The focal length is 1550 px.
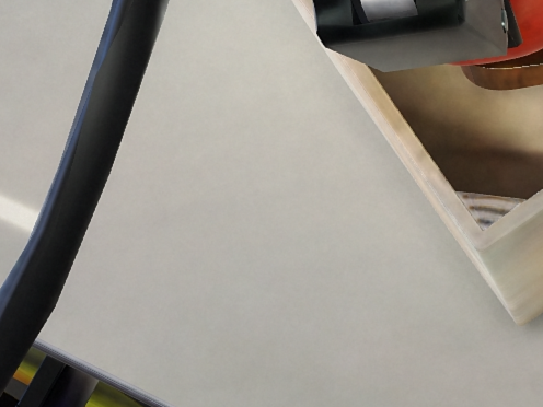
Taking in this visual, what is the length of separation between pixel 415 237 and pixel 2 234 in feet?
0.453

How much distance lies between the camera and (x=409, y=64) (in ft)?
1.055

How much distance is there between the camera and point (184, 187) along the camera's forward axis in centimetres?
49.9

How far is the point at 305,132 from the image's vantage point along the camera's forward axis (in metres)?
0.493

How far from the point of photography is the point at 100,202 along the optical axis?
1.659ft

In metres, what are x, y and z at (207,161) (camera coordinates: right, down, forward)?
(-0.020, -0.014, 0.500)

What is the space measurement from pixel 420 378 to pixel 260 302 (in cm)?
5.7

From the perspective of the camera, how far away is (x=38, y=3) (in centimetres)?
54.3

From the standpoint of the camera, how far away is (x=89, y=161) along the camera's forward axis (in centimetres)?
13.9

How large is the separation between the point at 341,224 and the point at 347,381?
0.163ft

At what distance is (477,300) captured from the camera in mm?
455

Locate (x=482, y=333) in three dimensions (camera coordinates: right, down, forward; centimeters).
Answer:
(6.1, 3.8, 45.1)

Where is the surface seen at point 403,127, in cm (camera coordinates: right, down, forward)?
(3.5, -2.0, 41.2)

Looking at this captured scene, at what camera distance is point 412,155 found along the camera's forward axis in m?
0.408

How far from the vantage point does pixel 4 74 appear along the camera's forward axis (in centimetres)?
53.6
